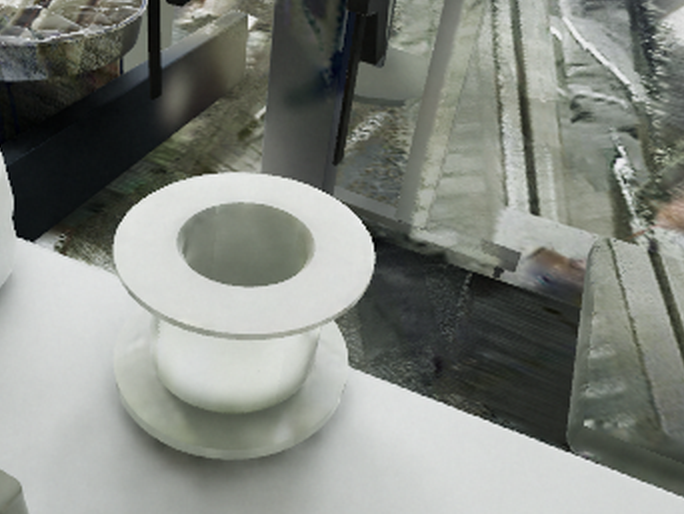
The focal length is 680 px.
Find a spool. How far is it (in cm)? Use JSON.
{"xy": [297, 265], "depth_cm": 15.0}
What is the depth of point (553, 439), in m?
1.443
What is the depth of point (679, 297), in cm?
107.4
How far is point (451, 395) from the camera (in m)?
1.510
